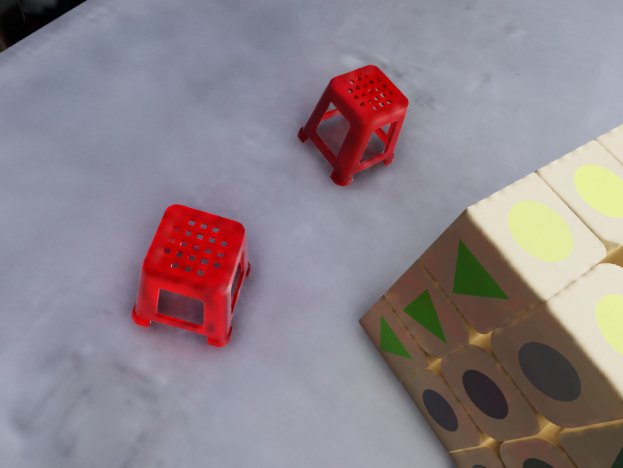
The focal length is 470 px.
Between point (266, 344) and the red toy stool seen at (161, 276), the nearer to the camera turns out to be the red toy stool seen at (161, 276).
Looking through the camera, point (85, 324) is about 17.0 cm away.
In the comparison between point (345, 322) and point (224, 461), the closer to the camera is point (224, 461).
